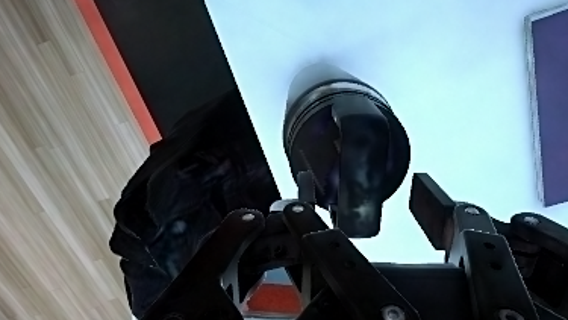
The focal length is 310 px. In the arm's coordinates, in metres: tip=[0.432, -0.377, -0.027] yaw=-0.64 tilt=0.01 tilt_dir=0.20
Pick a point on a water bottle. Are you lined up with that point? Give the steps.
Water bottle: pixel (306, 94)
Going straight down, the gripper lands at: (353, 173)
Gap right in the picture: about -0.027 m
Gap up in the picture: about 0.037 m
Picture right, in the arm's axes = (cos(yaw), sin(yaw)) = (cos(-0.64), sin(-0.64)) = (0.802, -0.597)
Picture up, in the arm's axes = (-sin(yaw), cos(yaw)) = (0.597, 0.802)
Move = gap right * picture right + gap up * picture up = -0.027 * (0.802, -0.597) + 0.037 * (0.597, 0.802) = (0.000, 0.046) m
New position = tip + move = (0.432, -0.377) + (0.000, 0.046) = (0.432, -0.331) m
Distance to move = sqrt(0.000^2 + 0.046^2) = 0.046 m
Lined up (within 0.02 m)? 0.046 >= 0.02, so no
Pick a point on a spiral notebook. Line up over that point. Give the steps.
Spiral notebook: pixel (562, 65)
Going straight down, the gripper lands at: (353, 173)
Gap right in the picture: about 0.300 m
Gap up in the picture: about 0.045 m
Picture right, in the arm's axes = (cos(yaw), sin(yaw)) = (cos(-0.64), sin(-0.64)) = (0.802, -0.597)
Picture up, in the arm's axes = (-sin(yaw), cos(yaw)) = (0.597, 0.802)
Move = gap right * picture right + gap up * picture up = 0.300 * (0.802, -0.597) + 0.045 * (0.597, 0.802) = (0.267, -0.143) m
New position = tip + move = (0.432, -0.377) + (0.267, -0.143) = (0.699, -0.520) m
Distance to move = sqrt(0.267^2 + (-0.143)^2) = 0.303 m
Lined up before moving (within 0.02 m)? 0.303 >= 0.02, so no
